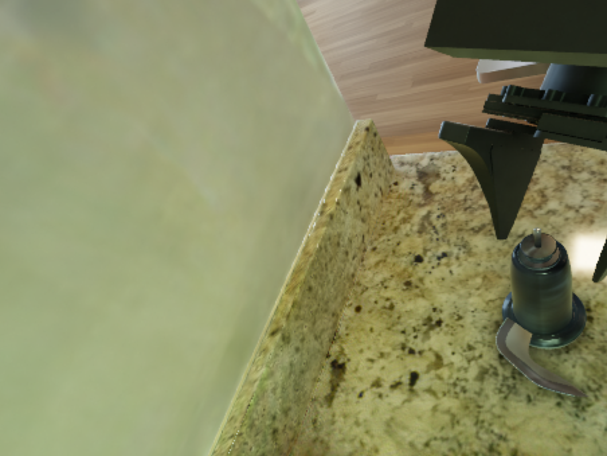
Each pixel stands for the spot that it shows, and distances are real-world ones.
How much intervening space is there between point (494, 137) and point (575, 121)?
60mm

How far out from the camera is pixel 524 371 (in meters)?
0.309

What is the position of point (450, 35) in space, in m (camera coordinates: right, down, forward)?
(0.065, -0.083, 0.163)

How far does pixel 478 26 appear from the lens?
15.3cm

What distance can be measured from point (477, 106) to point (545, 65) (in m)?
1.356

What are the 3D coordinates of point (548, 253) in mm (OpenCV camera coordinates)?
(170, 19, 246)

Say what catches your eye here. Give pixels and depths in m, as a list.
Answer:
- food processor blade (544, 280): 0.255 m

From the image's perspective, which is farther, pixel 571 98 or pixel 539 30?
pixel 571 98

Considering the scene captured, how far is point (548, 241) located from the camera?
251 millimetres

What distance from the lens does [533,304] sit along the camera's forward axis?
0.929 ft

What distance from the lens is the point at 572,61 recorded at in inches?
5.55

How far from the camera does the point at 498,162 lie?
0.237 m

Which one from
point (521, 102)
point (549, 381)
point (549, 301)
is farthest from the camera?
point (549, 381)

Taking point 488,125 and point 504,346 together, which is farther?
point 504,346

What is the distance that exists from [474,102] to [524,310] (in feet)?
5.884

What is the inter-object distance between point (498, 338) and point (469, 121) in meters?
1.675

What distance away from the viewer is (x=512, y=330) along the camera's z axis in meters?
0.334

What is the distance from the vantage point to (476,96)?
72.57 inches
